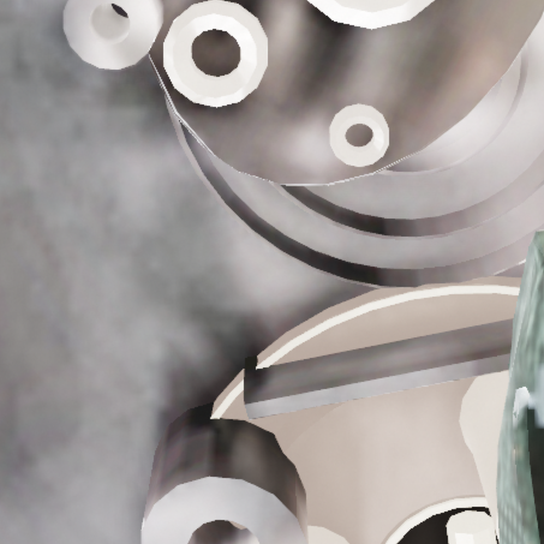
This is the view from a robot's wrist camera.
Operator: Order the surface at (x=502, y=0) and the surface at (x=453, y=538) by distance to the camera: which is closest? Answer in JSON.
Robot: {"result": "surface at (x=502, y=0)"}
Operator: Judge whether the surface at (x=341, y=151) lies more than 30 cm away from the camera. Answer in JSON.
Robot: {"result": false}
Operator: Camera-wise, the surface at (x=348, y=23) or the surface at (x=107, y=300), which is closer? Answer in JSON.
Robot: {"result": "surface at (x=348, y=23)"}
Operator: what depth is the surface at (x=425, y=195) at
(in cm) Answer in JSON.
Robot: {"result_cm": 19.3}
